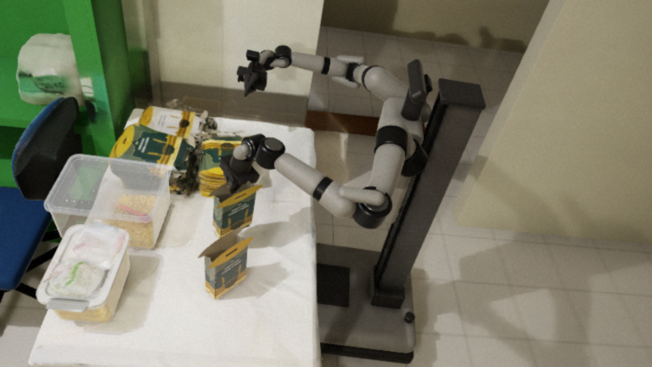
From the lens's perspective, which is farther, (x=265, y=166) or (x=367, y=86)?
(x=367, y=86)

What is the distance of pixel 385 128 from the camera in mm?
1372

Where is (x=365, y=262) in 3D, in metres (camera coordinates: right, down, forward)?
(0.176, 0.351, 2.295)

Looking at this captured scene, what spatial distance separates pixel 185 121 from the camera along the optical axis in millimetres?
1871

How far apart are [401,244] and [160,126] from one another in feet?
3.19

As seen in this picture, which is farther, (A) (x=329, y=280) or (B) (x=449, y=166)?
(A) (x=329, y=280)

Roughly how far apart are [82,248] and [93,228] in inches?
3.08

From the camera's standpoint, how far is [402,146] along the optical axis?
134.6 cm

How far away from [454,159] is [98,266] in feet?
3.47

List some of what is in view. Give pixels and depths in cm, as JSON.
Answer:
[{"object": "translucent plastic bag", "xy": [96, 240], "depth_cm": 132.4}, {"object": "clear plastic container", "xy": [121, 190], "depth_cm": 146.4}]

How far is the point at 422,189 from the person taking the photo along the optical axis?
1.70m

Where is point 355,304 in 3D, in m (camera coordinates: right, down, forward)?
(0.121, 0.501, 2.130)

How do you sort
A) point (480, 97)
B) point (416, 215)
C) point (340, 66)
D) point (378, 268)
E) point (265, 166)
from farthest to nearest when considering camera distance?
point (378, 268), point (340, 66), point (416, 215), point (480, 97), point (265, 166)

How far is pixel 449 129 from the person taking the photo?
151.9cm

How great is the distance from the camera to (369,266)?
2.28 metres

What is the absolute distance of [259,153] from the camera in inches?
49.53

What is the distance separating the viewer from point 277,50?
1858 millimetres

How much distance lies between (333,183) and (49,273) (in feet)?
2.39
